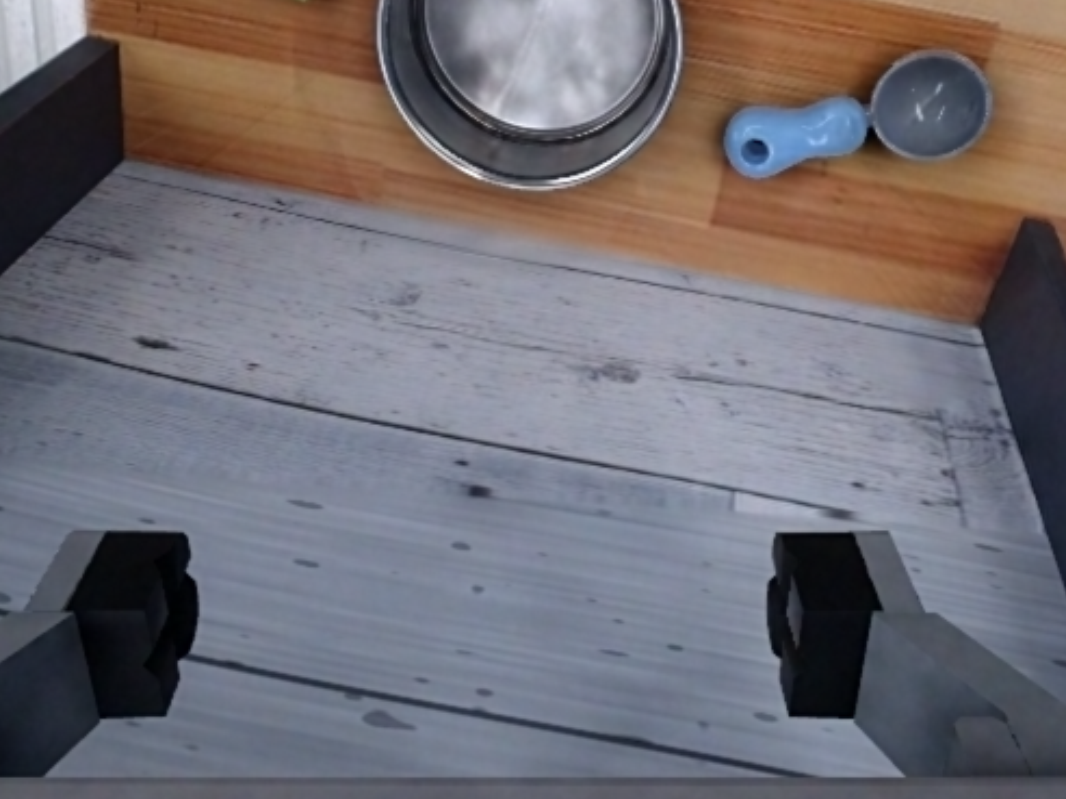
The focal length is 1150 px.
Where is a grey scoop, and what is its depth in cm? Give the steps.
Position in the image: (928, 100)
Endpoints: (728, 124), (991, 98)
Size in the image = √((991 - 728)² + (124 - 98)²) = 264 px
Physical size ≈ 8.2 cm
Depth = focal length × physical size / size in the image = 1150 × 8.2 / 264 = 35.7 cm
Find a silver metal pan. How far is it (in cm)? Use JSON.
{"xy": [501, 42], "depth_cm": 38.8}
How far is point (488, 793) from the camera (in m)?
0.103
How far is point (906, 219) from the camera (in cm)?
40.2
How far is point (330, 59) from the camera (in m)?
0.402
